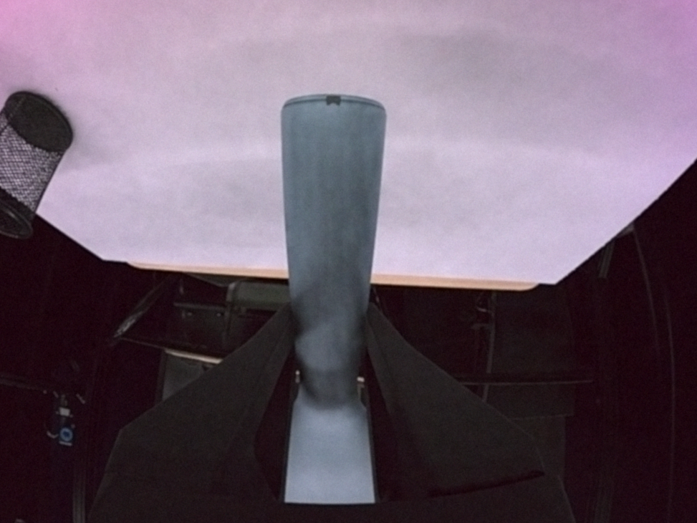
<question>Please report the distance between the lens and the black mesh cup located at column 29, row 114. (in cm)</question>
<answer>Estimated at 18.5 cm.</answer>
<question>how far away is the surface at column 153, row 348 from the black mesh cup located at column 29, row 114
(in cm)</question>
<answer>About 137.0 cm.</answer>
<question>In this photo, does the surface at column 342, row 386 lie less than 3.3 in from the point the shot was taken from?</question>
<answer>Nope</answer>
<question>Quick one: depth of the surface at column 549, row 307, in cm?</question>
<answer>139.1 cm.</answer>
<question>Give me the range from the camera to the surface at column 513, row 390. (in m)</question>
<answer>I'd say 1.269 m.</answer>
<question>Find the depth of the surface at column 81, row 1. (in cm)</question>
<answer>I'd estimate 11.3 cm.</answer>
